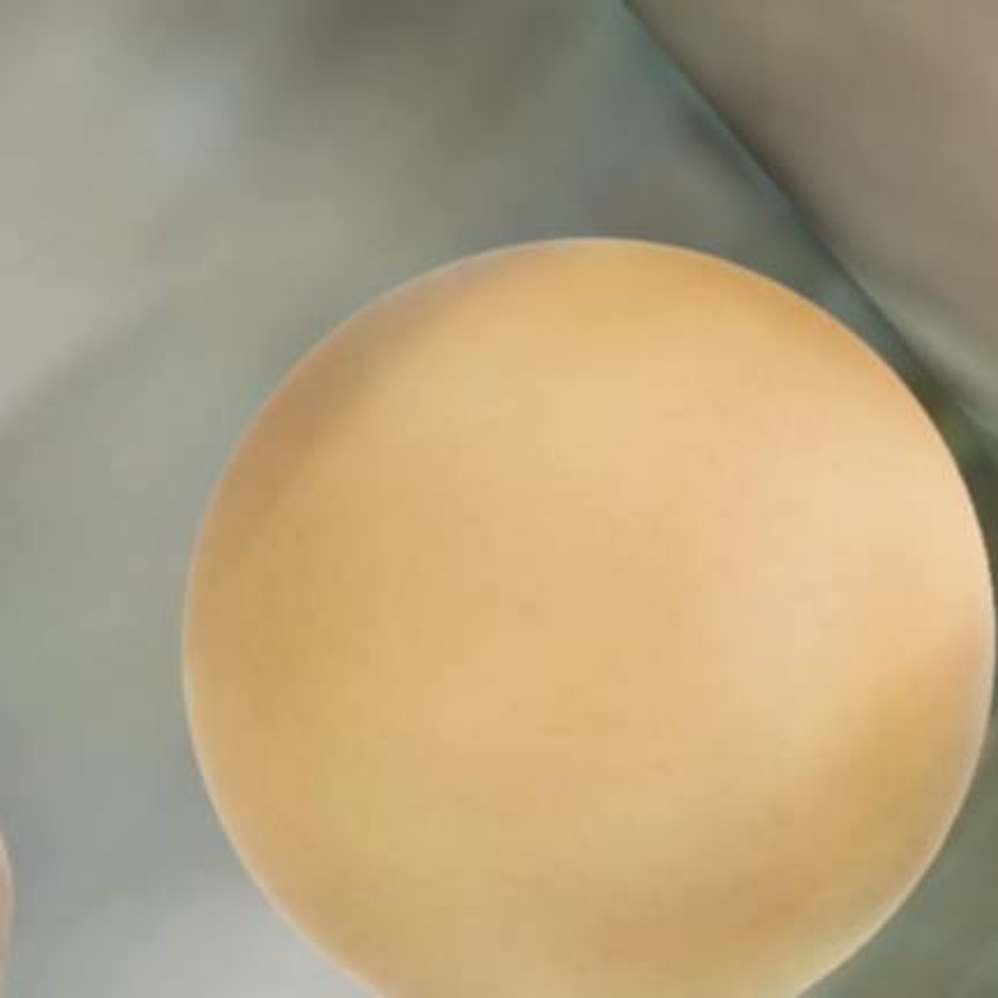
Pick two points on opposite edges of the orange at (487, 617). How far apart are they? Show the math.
Actual size ≈ 6.6 cm
Endpoints: (183, 617), (995, 617)
Size in pixels = 995 - 183 = 812 px
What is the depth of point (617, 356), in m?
0.08
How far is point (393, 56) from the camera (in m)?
0.12
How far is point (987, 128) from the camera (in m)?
0.09
